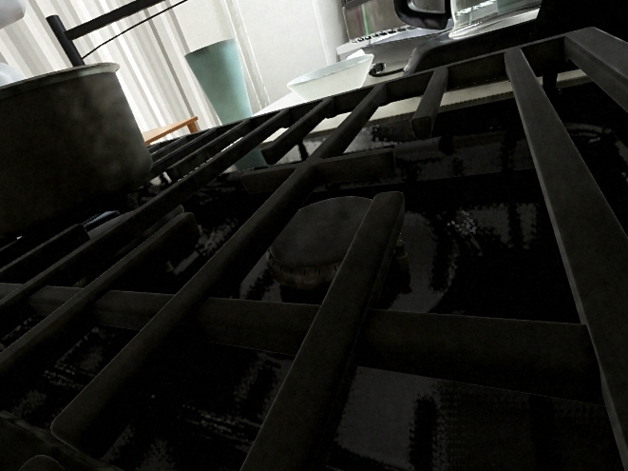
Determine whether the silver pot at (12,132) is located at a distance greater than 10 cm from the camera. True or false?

true

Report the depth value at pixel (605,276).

6.5 cm

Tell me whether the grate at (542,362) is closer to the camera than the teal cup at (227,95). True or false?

true

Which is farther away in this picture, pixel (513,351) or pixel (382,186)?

pixel (382,186)

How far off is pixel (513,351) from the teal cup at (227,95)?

58.3 cm

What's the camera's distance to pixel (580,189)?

9.0 cm

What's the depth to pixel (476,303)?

15.4 cm

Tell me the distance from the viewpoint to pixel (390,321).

7.4 cm

